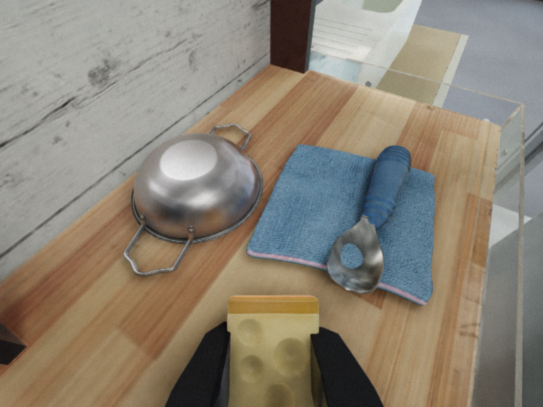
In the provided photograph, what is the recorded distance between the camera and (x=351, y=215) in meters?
0.173

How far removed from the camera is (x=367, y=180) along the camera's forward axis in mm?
190

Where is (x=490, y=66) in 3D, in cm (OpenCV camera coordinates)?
(112.5, -70.7, 135.0)

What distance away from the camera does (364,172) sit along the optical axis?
0.640ft

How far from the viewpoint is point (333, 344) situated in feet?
0.325

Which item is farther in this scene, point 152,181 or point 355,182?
point 355,182

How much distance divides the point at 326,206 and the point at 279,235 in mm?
39

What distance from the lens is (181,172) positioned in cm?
16.6

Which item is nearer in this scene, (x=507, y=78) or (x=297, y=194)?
(x=297, y=194)

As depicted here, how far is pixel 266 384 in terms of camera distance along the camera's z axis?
104 millimetres

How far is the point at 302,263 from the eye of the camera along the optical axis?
156 mm

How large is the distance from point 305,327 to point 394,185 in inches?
4.39

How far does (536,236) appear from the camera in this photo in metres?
0.425

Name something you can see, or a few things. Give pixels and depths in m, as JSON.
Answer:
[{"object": "spoon", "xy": [364, 238], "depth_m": 0.160}, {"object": "silver metal bowl", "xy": [187, 204], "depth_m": 0.159}]

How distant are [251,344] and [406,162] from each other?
157 mm

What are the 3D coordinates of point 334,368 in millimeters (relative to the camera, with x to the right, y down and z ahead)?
(21, 55, 88)

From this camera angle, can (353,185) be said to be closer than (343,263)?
No

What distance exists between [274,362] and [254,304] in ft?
0.079
